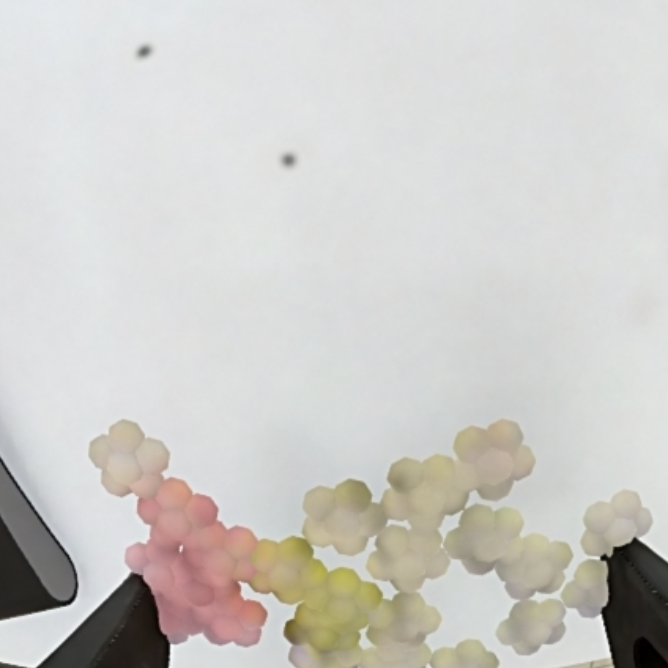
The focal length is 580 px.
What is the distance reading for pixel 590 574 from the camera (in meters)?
0.090

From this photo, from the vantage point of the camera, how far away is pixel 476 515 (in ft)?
0.287

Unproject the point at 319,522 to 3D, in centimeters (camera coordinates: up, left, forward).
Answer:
(-3.0, 0.3, 8.9)

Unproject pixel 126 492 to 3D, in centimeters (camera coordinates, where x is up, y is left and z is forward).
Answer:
(-2.6, 3.4, 8.8)

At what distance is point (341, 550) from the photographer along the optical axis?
89mm

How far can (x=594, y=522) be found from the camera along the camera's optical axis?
8.7 cm

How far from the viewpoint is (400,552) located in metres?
0.089

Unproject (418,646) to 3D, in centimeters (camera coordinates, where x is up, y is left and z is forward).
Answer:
(-5.7, -1.5, 9.5)

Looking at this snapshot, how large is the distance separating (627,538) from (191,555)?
0.074 meters

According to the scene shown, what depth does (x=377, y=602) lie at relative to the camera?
0.302ft

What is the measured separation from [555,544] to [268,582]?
0.049 meters

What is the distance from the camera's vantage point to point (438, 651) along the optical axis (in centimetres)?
9.8

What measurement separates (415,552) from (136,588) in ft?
0.156

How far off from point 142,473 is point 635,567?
81 mm

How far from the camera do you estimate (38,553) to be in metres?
0.150

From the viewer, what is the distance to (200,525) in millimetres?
89
